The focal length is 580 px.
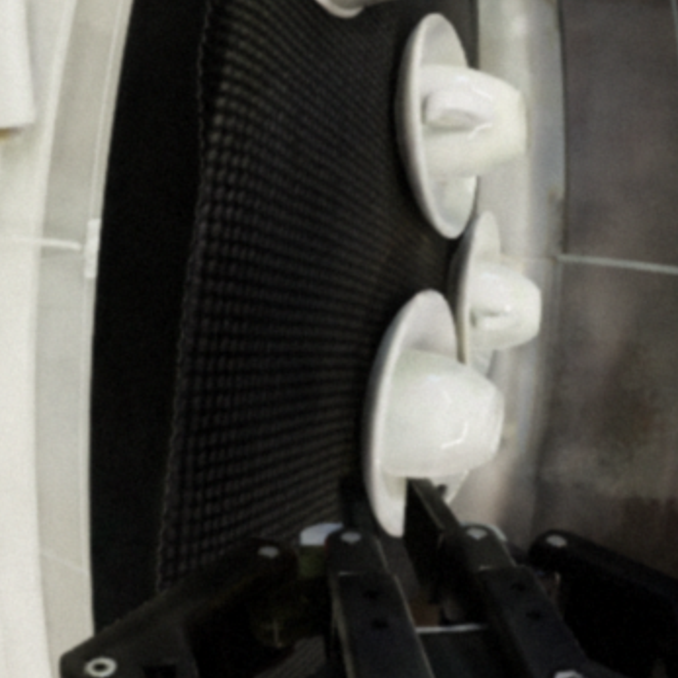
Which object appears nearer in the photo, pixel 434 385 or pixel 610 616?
pixel 610 616

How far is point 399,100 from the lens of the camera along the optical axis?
0.815 feet

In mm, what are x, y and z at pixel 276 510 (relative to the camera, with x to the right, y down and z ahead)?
(-22, 60, 196)

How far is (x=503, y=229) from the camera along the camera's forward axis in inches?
17.76

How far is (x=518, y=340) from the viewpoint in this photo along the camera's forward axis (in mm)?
380

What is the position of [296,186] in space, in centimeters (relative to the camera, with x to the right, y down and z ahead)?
(-1.4, -5.2, 19.2)

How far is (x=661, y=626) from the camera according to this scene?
9.3 centimetres

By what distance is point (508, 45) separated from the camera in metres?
0.447

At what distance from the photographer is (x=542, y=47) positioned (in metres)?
0.435

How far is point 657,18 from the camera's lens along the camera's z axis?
0.392 m

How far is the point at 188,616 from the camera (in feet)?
0.292

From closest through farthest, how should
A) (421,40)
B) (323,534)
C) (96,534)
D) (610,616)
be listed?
(610,616) < (323,534) < (96,534) < (421,40)

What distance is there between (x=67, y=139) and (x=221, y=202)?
0.647 meters

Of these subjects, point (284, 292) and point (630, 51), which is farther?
point (630, 51)

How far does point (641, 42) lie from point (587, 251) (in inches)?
7.55

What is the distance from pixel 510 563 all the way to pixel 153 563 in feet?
0.364

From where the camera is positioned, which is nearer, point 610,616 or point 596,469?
point 610,616

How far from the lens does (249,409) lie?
0.174 m

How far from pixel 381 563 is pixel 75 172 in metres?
0.696

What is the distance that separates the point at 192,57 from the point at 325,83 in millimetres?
60

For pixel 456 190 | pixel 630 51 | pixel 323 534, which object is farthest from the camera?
pixel 630 51

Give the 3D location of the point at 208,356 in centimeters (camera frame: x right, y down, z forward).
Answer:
(-3.6, 0.4, 15.5)

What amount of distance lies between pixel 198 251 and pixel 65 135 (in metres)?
0.660
